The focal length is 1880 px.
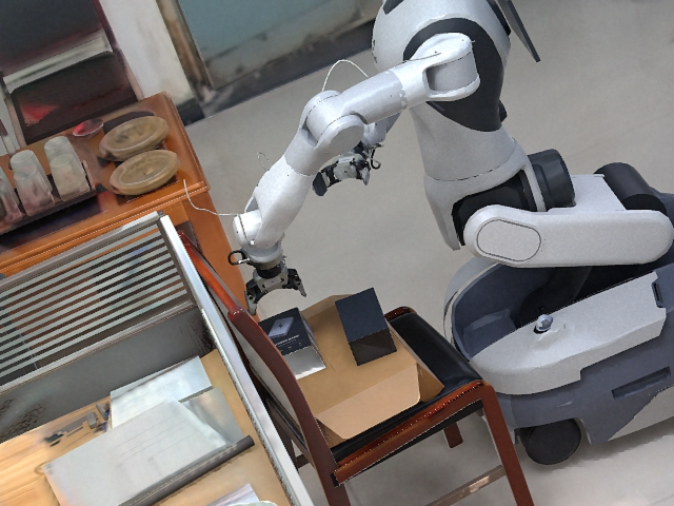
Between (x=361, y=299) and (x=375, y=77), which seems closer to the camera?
(x=375, y=77)

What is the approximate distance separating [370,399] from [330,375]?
142mm

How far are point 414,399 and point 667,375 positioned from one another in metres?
0.690

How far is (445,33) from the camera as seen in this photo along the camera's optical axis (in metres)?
4.094

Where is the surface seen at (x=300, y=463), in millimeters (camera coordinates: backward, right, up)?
(-4576, -88, -512)

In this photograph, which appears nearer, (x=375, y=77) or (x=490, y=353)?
(x=375, y=77)

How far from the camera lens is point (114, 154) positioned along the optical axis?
540.8cm

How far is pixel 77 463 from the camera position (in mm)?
3802

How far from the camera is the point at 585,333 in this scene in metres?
4.368

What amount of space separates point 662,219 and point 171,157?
1.516 meters

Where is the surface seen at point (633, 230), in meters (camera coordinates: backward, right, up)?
(-4.403, 0.695, 0.053)

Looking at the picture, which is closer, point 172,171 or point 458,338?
point 458,338

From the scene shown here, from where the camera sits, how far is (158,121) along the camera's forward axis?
549.6cm

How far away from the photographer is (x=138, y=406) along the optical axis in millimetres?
3938

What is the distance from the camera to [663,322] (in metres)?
4.350

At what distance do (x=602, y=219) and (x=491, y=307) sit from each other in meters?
0.479

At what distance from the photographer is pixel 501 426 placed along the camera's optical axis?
4248 millimetres

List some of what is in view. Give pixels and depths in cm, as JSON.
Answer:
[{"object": "red dish", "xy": [85, 132], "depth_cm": 566.7}, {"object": "upturned drinking glass", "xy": [67, 177], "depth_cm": 527.2}, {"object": "shallow brown dish", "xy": [144, 137], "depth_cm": 549.0}, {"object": "black box", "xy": [367, 341], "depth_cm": 417.2}]
